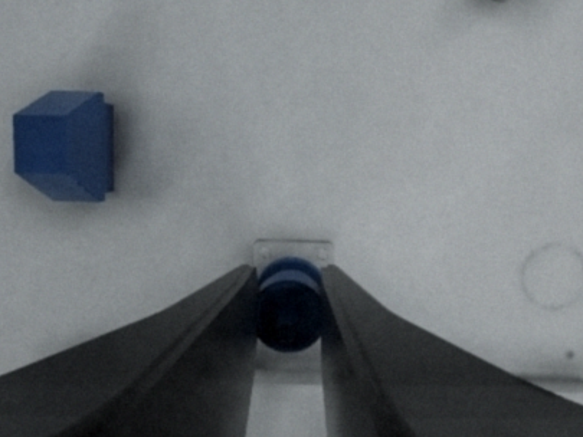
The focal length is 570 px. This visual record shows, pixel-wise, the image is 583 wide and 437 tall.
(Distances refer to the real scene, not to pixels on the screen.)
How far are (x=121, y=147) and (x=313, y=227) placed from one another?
0.045m

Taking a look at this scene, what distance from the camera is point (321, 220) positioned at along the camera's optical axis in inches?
4.85

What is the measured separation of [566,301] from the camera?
12.3cm

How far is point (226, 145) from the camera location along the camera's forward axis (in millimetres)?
122

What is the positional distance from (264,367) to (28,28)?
8.9cm

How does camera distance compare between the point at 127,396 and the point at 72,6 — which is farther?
the point at 72,6

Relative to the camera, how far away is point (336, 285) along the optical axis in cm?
7.9

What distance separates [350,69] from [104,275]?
7.0 centimetres

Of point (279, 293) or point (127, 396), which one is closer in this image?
point (127, 396)

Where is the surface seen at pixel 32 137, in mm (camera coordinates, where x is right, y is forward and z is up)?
(-43, 97, 14)

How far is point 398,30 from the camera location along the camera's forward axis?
119 millimetres

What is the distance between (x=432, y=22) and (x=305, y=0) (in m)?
0.027

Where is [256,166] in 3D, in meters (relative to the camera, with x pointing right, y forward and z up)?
(-0.007, 0.123, 0.011)

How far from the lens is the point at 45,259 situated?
126 mm

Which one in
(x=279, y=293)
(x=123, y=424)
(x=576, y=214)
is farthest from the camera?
(x=576, y=214)

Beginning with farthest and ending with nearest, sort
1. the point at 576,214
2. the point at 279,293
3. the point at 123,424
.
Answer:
the point at 576,214
the point at 279,293
the point at 123,424

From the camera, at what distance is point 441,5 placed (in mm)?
118

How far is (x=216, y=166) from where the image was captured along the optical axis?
0.403ft

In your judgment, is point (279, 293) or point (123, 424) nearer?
point (123, 424)

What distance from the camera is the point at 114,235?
12.5 centimetres

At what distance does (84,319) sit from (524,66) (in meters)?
0.110

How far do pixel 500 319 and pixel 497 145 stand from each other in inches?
1.50

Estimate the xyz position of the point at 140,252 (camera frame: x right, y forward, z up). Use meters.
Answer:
(-0.033, 0.125, -0.007)
